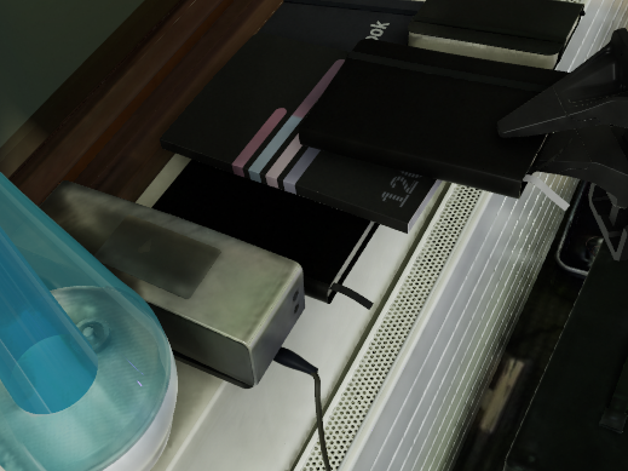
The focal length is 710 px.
- depth to the black book at (455,107): 47 cm
- greater camera distance (point (600,453), the black notebook at (226,127)): point (600,453)
- farthest of point (480,455) and point (363,285): point (480,455)
- depth at point (488,373): 130 cm
